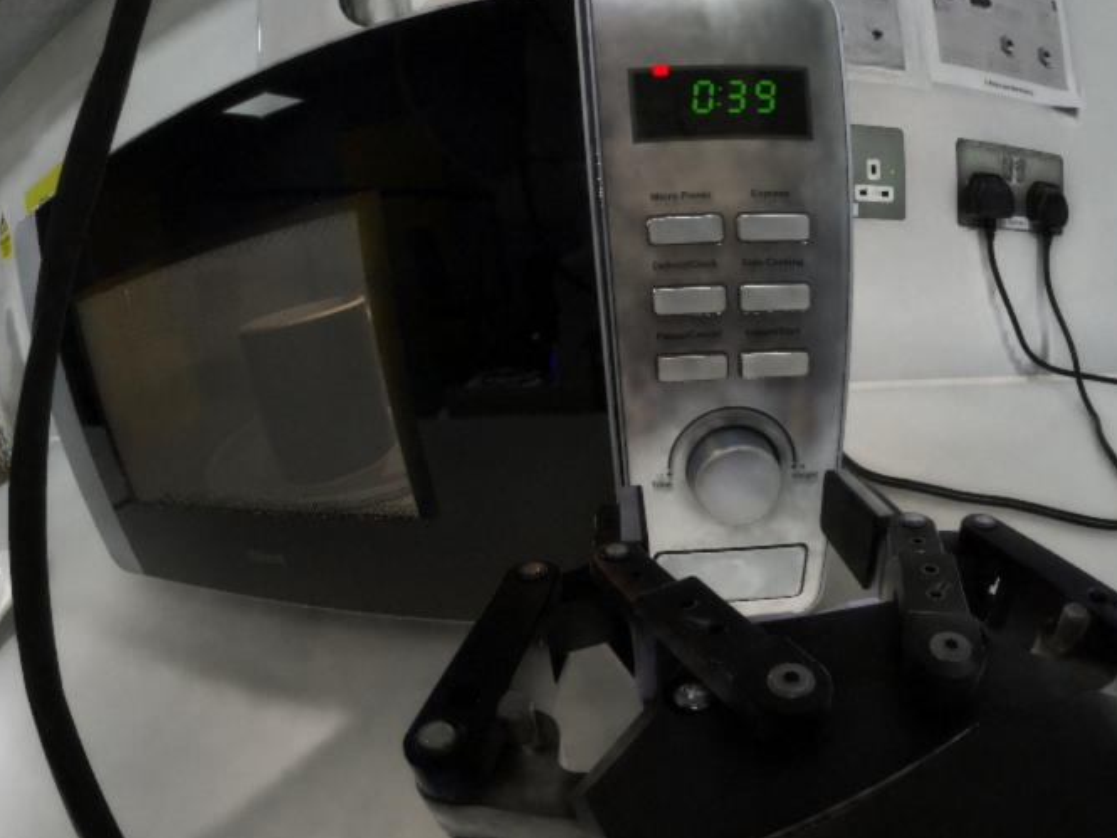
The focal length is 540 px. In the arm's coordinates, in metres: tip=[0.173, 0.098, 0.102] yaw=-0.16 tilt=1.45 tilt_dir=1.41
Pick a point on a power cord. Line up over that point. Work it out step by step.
Power cord: at (862, 471)
Spot straight below the gripper: (723, 676)
Error right in the picture ≈ 0.122 m
Error up in the picture ≈ 0.143 m
Picture right, in the arm's axes = (cos(yaw), sin(yaw)) = (cos(-0.16), sin(-0.16)) = (0.987, -0.159)
Picture up, in the arm's axes = (-sin(yaw), cos(yaw)) = (0.159, 0.987)
Move = error right · picture right + error up · picture up = 0.122 · (0.987, -0.159) + 0.143 · (0.159, 0.987) = (0.143, 0.122) m
Goal = tip + move = (0.173, 0.098) + (0.143, 0.122) = (0.316, 0.220) m
Distance to move = √(0.143² + 0.122²) = 0.188 m
Lined up before moving (within 0.02 m)? 0.188 ≥ 0.02, so no
